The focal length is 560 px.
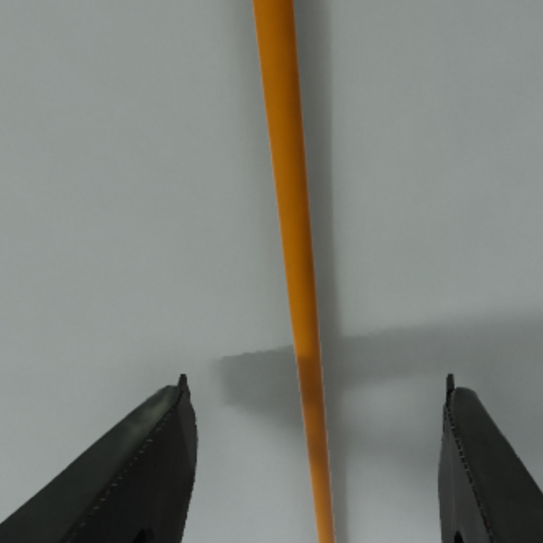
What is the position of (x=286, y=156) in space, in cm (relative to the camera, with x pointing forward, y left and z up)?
(6.4, -0.2, 1.3)

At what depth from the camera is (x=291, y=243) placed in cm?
7.3

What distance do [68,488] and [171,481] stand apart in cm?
2.0

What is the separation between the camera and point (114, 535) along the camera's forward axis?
2.79 inches

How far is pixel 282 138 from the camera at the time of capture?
0.063m

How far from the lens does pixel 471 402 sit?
7.8cm

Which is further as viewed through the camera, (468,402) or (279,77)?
(468,402)

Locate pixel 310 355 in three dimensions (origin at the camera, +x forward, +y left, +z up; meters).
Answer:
(0.089, -0.007, -0.012)

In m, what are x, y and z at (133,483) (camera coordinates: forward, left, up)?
(0.075, 0.016, -0.025)

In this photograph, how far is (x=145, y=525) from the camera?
0.079m

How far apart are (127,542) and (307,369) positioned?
32 millimetres

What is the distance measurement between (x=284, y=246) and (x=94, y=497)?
3.5 cm

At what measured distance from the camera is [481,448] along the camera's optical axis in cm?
6.8

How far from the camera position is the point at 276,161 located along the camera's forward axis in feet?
0.215

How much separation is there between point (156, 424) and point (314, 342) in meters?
0.024

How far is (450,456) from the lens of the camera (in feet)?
0.248

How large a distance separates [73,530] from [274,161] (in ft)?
0.142

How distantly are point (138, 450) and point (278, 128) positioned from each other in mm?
44

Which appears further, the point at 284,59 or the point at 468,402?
the point at 468,402

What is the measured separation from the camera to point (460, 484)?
2.70 inches
